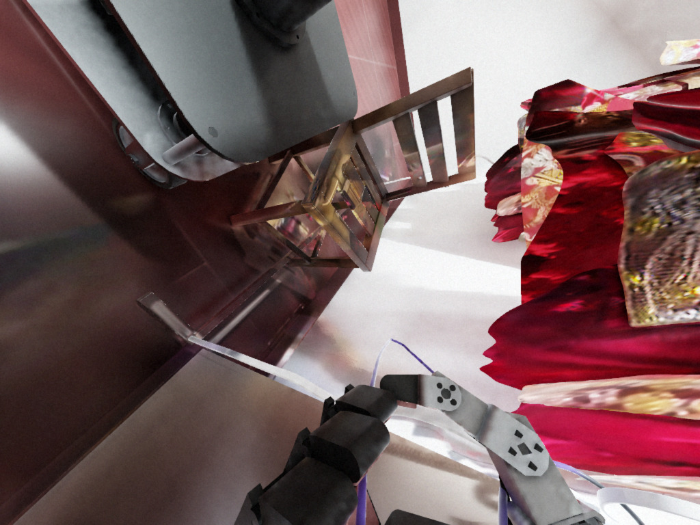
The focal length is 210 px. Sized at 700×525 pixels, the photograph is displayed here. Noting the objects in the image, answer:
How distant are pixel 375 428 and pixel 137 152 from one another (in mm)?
634

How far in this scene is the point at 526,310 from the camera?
1.043 ft

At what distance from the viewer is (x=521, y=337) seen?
32.9cm

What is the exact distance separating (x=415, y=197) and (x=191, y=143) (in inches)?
71.50

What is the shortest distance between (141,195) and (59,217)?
0.141 m

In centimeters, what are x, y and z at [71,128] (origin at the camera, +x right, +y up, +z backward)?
(-56.2, 26.9, -43.3)

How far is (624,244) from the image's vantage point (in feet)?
0.817

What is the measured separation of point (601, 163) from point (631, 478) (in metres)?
0.473

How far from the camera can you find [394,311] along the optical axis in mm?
845

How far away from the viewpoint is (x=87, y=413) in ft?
1.487

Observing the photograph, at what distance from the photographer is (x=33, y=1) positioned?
0.845 ft

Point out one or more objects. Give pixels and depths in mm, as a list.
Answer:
- wooden chair (370, 198): 754 mm

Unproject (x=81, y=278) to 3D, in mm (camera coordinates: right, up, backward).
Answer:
(-557, -33, -445)

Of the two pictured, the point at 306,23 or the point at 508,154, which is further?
the point at 508,154

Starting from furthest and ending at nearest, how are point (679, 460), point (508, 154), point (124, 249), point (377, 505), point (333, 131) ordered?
point (508, 154) > point (333, 131) > point (124, 249) > point (679, 460) > point (377, 505)

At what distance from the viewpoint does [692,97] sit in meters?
0.240

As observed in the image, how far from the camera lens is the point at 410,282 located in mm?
960

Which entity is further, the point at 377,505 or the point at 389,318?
the point at 389,318
